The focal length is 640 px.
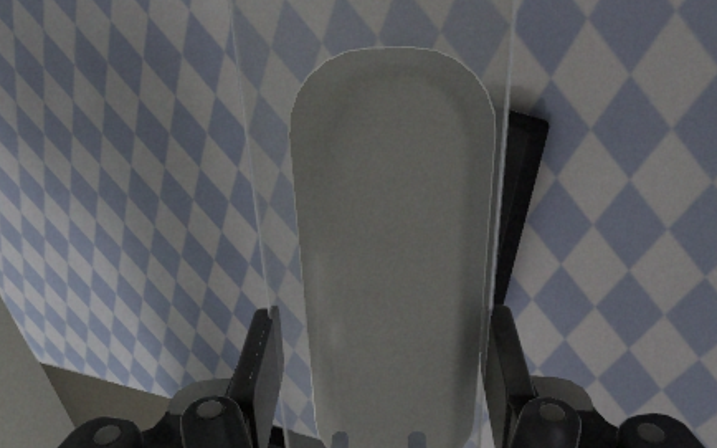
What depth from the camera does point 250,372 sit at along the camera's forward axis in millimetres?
141

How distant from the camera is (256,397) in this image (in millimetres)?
137

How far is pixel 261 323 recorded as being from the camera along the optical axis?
0.520 feet

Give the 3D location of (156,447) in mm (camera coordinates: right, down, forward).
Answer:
(-40, 44, 125)

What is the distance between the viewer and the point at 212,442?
0.118 meters

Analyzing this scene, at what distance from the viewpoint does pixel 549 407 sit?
12.3 centimetres

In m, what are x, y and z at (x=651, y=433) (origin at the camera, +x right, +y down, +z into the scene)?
(0.055, 0.039, 0.115)

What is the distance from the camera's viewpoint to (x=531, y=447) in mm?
115

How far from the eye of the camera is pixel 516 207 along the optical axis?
0.357 meters

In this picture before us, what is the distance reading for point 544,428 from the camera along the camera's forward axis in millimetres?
119

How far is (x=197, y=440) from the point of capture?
0.389ft
